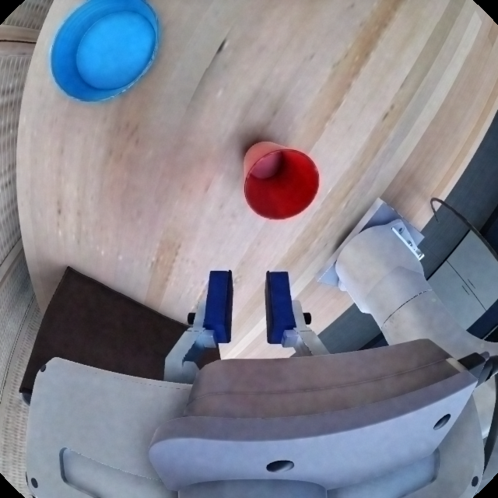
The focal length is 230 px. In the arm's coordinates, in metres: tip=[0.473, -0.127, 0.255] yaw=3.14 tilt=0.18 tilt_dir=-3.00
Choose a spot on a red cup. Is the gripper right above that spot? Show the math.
Red cup: at (281, 175)
Spot straight below the gripper: (221, 165)
Error right in the picture ≈ 0.074 m
Error up in the picture ≈ -0.014 m
Picture right, in the arm's axes = (cos(yaw), sin(yaw)) = (cos(3.14), sin(3.14)) = (-1.000, 0.002)
Picture up, in the arm's axes = (-sin(yaw), cos(yaw)) = (-0.002, -1.000)
Move = error right · picture right + error up · picture up = 0.074 · (-1.000, 0.002) + (-0.014) · (-0.002, -1.000) = (-0.074, 0.014) m
Goal = tip + move = (0.473, -0.127) + (-0.074, 0.014) = (0.399, -0.113) m
Length of the move = √((-0.074)² + 0.014²) = 0.075 m
Lined up (within 0.02 m)? 0.075 ≥ 0.02, so no
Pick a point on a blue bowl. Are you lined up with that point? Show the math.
Blue bowl: at (124, 36)
Spot straight below the gripper: (221, 165)
Error right in the picture ≈ -0.099 m
Error up in the picture ≈ 0.177 m
Picture right, in the arm's axes = (cos(yaw), sin(yaw)) = (cos(3.14), sin(3.14)) = (-1.000, 0.002)
Picture up, in the arm's axes = (-sin(yaw), cos(yaw)) = (-0.002, -1.000)
Move = error right · picture right + error up · picture up = -0.099 · (-1.000, 0.002) + 0.177 · (-0.002, -1.000) = (0.099, -0.177) m
Goal = tip + move = (0.473, -0.127) + (0.099, -0.177) = (0.572, -0.304) m
Length of the move = √(0.099² + (-0.177)²) = 0.203 m
Lined up (within 0.02 m)? 0.203 ≥ 0.02, so no
